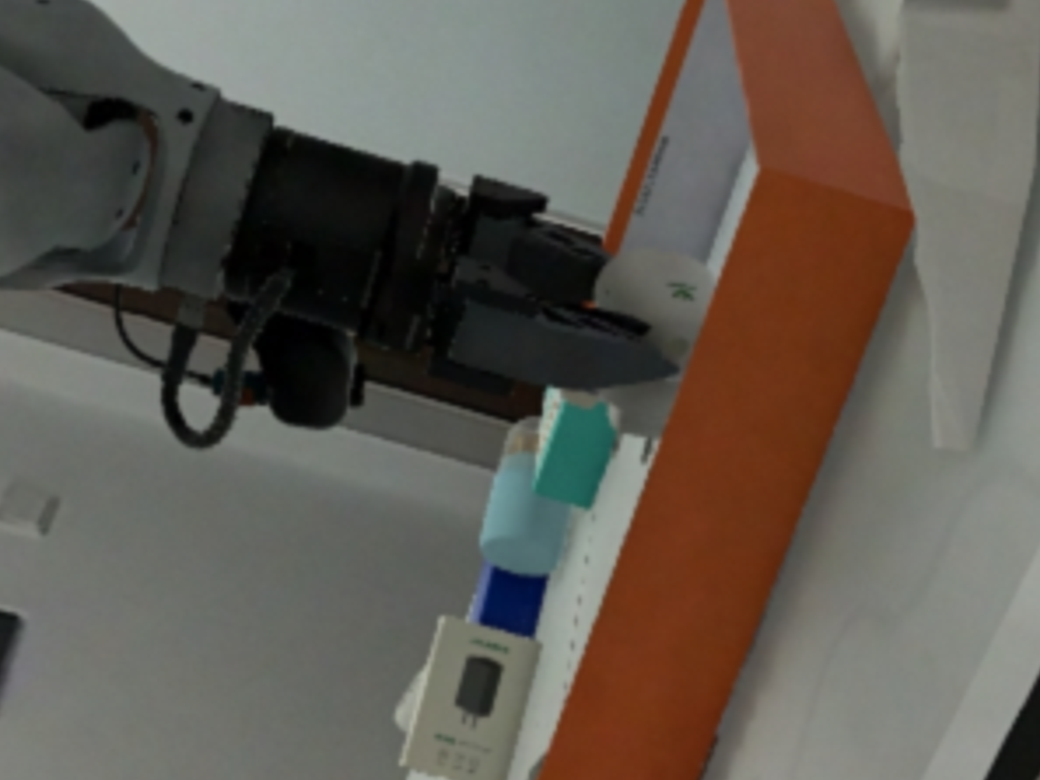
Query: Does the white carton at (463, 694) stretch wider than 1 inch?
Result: yes
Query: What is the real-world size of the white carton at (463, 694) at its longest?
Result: approx. 3.0 inches
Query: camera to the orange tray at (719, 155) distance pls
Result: approx. 35.9 inches
